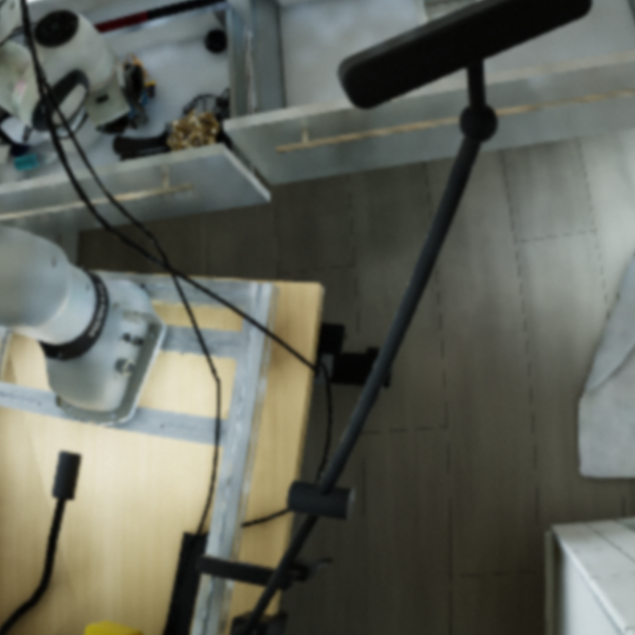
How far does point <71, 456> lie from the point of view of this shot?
40.5 inches.

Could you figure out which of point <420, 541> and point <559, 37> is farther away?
Point <420, 541>.

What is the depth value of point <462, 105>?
41.9 inches.

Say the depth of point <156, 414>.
42.3 inches.

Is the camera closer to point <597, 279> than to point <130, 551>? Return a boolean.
False

